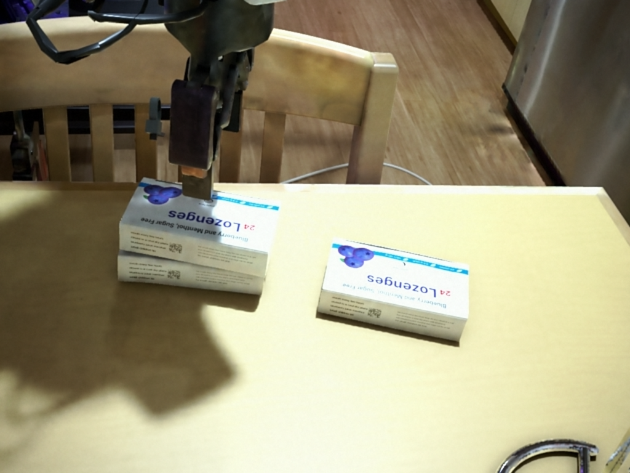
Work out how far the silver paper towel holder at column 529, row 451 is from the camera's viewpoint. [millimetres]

Approximately 566 mm.

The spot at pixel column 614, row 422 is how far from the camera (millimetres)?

Approximately 607 mm.

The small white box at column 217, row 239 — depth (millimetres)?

Approximately 618 mm.

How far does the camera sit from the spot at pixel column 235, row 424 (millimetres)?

Approximately 560 mm.

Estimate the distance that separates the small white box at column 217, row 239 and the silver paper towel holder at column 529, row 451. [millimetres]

Approximately 284 mm.

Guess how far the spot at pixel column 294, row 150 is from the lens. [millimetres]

Approximately 2179 mm.

